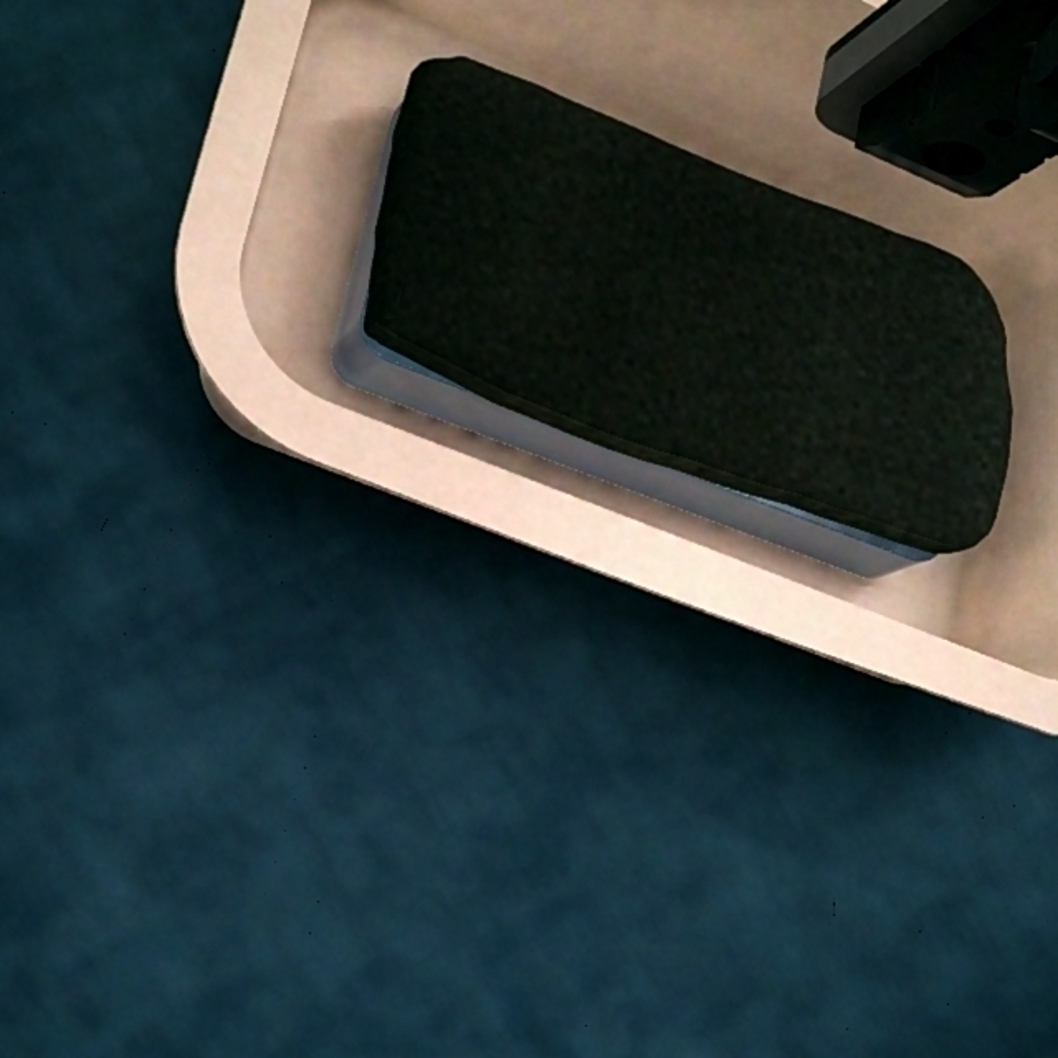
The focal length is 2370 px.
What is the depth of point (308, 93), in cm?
39.2
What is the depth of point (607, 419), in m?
0.374
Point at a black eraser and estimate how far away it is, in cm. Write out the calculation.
Pixel: (733, 291)
Opposite edges: (368, 206), (1009, 446)
Apparent span = sqrt((1009 - 368)^2 + (446 - 206)^2) = 684 px
Actual span: about 11.6 cm
Distance = focal length * actual span / apparent span = 2370 * 11.6 / 684 = 40.2 cm
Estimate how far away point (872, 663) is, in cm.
35.6
